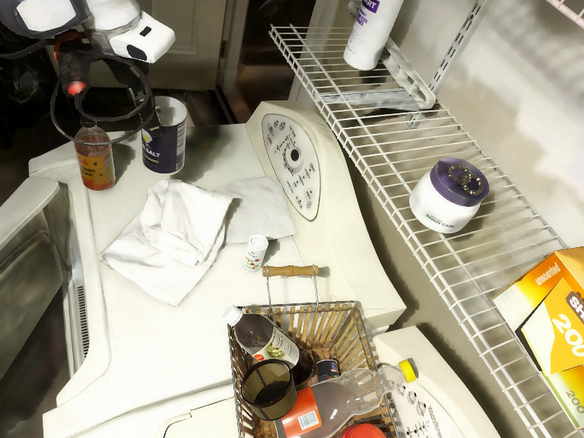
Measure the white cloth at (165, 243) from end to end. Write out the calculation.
Actual span ~ 23.9 cm
Edge pixels: (138, 284), (203, 189)
Apparent span = sqrt((203 - 138)**2 + (284 - 189)**2) = 115 px
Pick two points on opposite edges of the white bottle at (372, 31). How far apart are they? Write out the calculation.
Actual span ~ 7.8 cm
Edge pixels: (353, 23), (387, 37)
Apparent span = sqrt((387 - 353)**2 + (37 - 23)**2) = 37 px
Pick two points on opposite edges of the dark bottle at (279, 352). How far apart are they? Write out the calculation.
Actual span ~ 16.1 cm
Edge pixels: (238, 320), (309, 376)
Apparent span = sqrt((309 - 238)**2 + (376 - 320)**2) = 90 px
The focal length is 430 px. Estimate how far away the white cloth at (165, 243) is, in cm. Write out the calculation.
Depth = focal length * actual span / apparent span = 430 * 23.9 / 115 = 89.4 cm
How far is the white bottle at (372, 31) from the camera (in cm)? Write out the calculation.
Depth = focal length * actual span / apparent span = 430 * 7.8 / 37 = 90.6 cm
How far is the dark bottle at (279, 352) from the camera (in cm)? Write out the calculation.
Depth = focal length * actual span / apparent span = 430 * 16.1 / 90 = 76.9 cm
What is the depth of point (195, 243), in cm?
89.4
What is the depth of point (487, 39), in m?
0.879
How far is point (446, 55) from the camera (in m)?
0.955
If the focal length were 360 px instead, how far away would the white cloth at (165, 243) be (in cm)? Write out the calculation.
Depth = focal length * actual span / apparent span = 360 * 23.9 / 115 = 74.8 cm
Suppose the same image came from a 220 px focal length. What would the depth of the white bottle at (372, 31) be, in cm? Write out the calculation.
Depth = focal length * actual span / apparent span = 220 * 7.8 / 37 = 46.4 cm
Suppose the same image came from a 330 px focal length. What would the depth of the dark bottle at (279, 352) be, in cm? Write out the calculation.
Depth = focal length * actual span / apparent span = 330 * 16.1 / 90 = 59.0 cm
